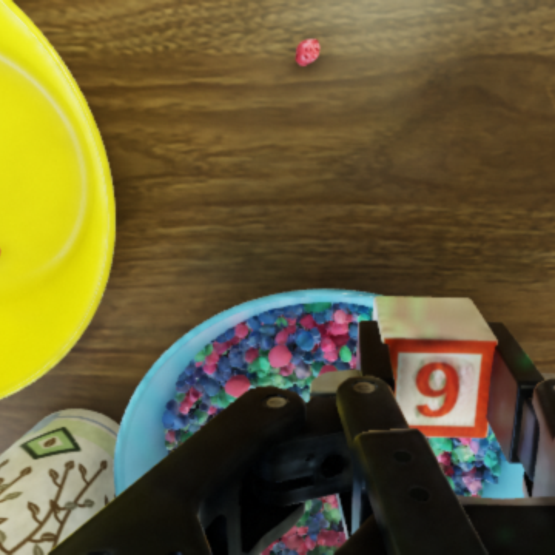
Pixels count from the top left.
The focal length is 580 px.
**Using the camera on my hand, how far up or down is the blue bowl near x=158, y=386 from where I point?**
43 millimeters down

**Please estimate how far the blue bowl near x=158, y=386 lies ahead of the gripper tips along its pointing axis.**
57 millimeters

**am i left of the blue bowl near x=158, y=386**
no

